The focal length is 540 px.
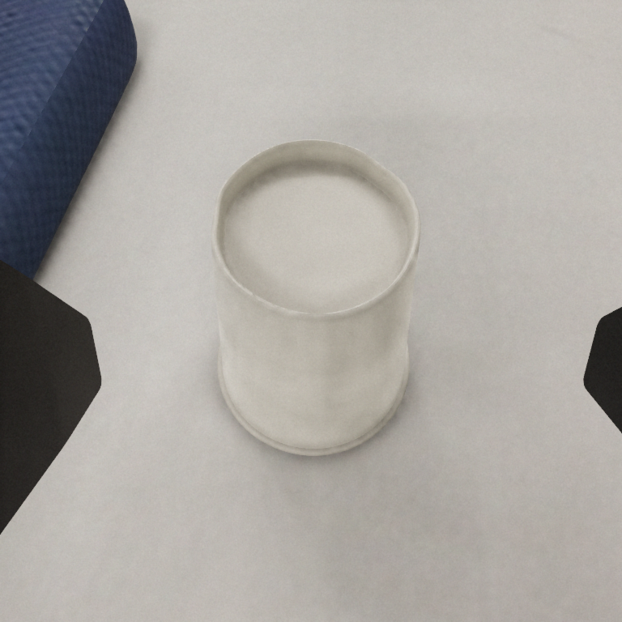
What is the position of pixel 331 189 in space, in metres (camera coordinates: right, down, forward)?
(0.006, -0.033, 0.146)

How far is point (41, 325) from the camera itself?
6.4 cm

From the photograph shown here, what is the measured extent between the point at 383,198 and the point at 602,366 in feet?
0.27

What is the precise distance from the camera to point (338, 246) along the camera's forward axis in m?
0.14

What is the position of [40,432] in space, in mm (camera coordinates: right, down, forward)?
(-32, 15, 64)

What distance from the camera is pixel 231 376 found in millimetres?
186

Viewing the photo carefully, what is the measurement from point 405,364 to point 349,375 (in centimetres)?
7.1

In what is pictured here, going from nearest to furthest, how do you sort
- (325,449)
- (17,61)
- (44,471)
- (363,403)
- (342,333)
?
(44,471) → (342,333) → (363,403) → (325,449) → (17,61)

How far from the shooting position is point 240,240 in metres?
0.14

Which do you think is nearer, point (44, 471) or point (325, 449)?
point (44, 471)

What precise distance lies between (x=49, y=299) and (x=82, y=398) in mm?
17

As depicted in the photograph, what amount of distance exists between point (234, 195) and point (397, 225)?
0.04 metres

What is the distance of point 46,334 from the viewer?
0.07 metres

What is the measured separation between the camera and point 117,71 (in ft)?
0.88

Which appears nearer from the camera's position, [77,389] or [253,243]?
[77,389]

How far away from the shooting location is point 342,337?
0.13 m

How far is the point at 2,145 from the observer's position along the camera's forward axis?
0.691 ft
